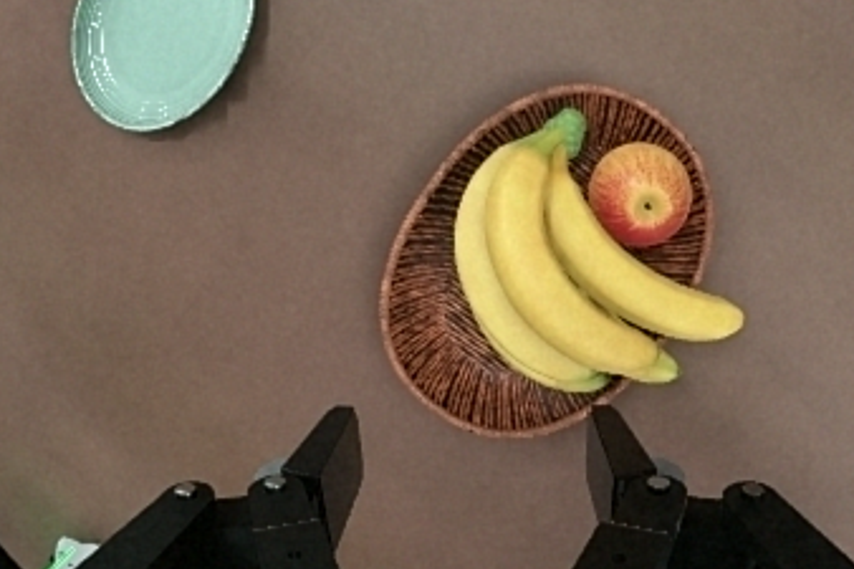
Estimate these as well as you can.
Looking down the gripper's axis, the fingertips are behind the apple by 23.0 centimeters.
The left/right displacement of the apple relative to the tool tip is 10.8 centimeters to the right.
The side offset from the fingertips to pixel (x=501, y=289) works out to 1.0 centimeters to the right.
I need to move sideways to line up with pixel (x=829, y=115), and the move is 28.7 centimeters to the right.
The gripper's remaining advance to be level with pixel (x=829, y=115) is 30.0 centimeters.
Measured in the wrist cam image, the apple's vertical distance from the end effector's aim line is 5.5 centimeters up.
